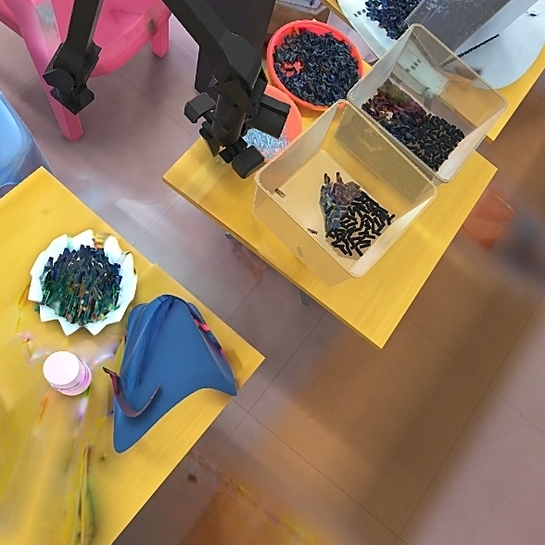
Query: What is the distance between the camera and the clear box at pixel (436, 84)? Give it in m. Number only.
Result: 1.23
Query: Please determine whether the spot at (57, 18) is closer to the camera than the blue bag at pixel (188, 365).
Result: no
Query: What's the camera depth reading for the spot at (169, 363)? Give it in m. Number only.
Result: 0.79
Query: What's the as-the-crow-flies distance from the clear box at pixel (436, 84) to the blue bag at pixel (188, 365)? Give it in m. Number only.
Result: 0.92
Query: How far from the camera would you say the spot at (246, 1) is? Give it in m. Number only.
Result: 1.33
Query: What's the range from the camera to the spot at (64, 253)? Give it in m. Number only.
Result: 0.90
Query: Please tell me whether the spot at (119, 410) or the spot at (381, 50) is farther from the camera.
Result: spot at (381, 50)
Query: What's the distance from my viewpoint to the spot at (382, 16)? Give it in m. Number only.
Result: 1.34
